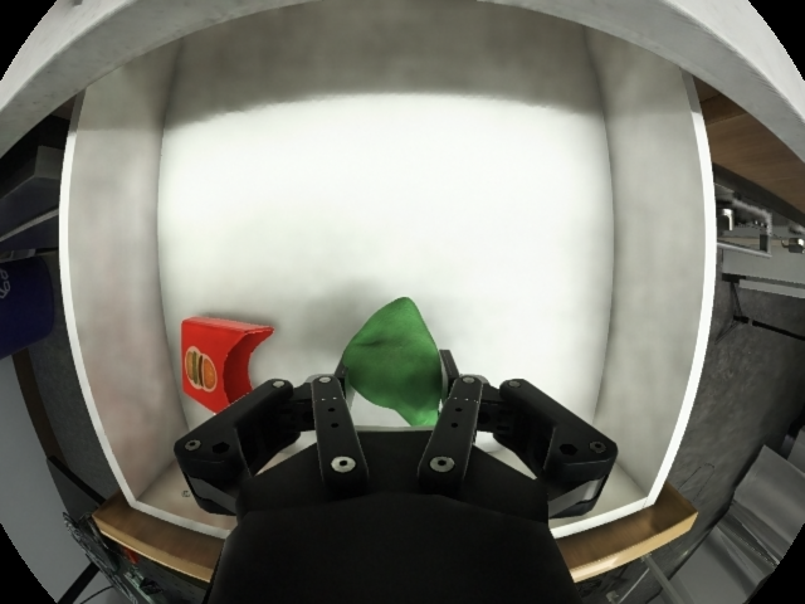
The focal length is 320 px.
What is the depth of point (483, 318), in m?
0.215
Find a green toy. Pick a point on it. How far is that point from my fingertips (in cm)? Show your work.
Where the fingertips would meet: at (397, 364), depth ≈ 17.4 cm
Green toy: at (413, 376), depth ≈ 13.9 cm
Forward = object depth - fingertip depth = 13.9 - 17.4 = -3.5 cm
Right of the fingertips ≈ 0.7 cm
Down from the fingertips ≈ -0.2 cm
Total distance = √(forward² + right² + down²) = √((-3.5)² + 0.7² + (-0.2)²) = 3.6 cm
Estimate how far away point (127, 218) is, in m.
0.162
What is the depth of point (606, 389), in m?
0.216
